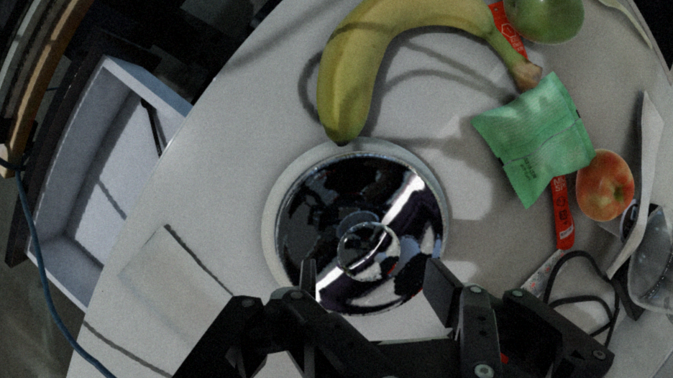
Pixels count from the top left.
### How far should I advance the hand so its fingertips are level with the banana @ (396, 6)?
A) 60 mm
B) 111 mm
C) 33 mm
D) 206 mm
A)

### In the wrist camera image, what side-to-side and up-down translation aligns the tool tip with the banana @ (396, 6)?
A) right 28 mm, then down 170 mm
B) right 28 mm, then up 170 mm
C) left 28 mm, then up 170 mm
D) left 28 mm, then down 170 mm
B)

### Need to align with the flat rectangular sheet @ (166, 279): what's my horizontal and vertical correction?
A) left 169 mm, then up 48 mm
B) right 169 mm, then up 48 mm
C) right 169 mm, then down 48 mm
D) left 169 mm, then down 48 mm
D)

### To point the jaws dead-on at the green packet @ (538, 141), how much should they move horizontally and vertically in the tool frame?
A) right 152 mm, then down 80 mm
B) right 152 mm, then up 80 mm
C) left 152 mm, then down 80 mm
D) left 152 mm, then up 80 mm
B)

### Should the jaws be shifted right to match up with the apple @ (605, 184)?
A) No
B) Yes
B)

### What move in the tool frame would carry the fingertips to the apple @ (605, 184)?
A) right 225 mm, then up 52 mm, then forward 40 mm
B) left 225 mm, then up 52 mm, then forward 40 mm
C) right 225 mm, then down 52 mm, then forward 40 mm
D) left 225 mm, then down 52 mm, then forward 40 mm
A)

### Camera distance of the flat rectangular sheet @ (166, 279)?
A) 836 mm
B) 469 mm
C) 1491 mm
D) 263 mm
D)

